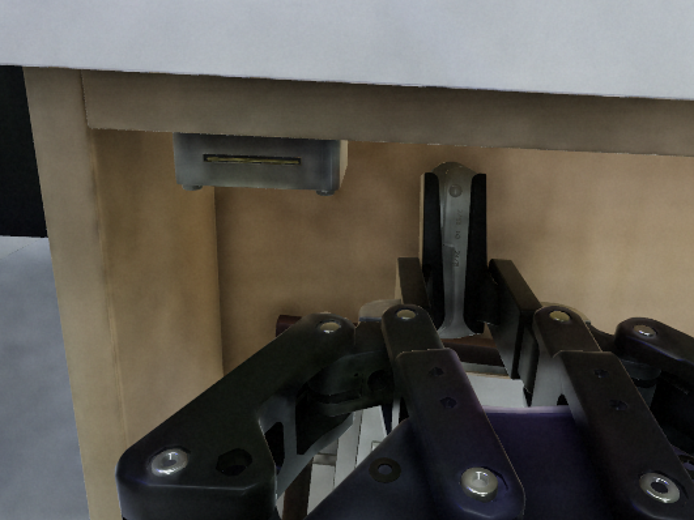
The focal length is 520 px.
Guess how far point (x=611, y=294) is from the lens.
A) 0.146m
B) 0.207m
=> B) 0.207m
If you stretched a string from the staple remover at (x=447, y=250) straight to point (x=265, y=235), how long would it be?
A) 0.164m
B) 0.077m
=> B) 0.077m
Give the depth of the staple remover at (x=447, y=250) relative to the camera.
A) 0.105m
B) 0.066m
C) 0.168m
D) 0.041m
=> C) 0.168m
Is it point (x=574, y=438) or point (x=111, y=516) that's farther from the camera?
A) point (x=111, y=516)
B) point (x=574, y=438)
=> A) point (x=111, y=516)
